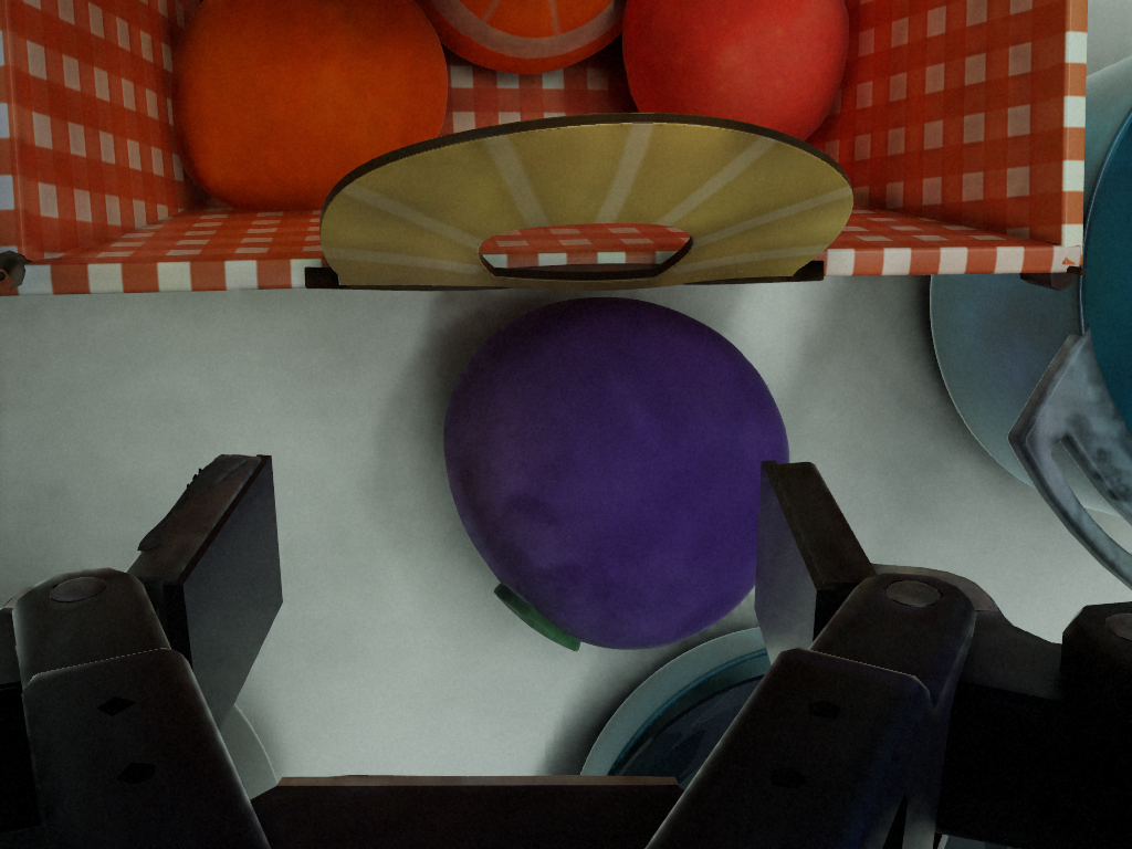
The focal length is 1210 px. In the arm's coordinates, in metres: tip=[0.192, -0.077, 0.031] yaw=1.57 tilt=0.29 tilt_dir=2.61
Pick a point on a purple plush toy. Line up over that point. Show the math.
Purple plush toy: at (672, 422)
Spot straight below the gripper: (471, 451)
Offset right in the image ≈ 0.038 m
Offset up in the image ≈ 0.006 m
Image right, in the arm's axes = (cos(yaw), sin(yaw)) = (cos(1.57), sin(1.57)) = (0.001, 1.000)
Image up, in the arm's axes = (-sin(yaw), cos(yaw)) = (-1.000, 0.001)
Move = offset right * image right + offset up * image up = 0.038 * (0.001, 1.000) + 0.006 * (-1.000, 0.001) = (-0.006, 0.038) m
New position = tip + move = (0.192, -0.077) + (-0.006, 0.038) = (0.186, -0.039) m
Length of the move = sqrt((-0.006)^2 + 0.038^2) = 0.038 m
Lined up before the move (within 0.02 m)? 0.038 >= 0.02, so no
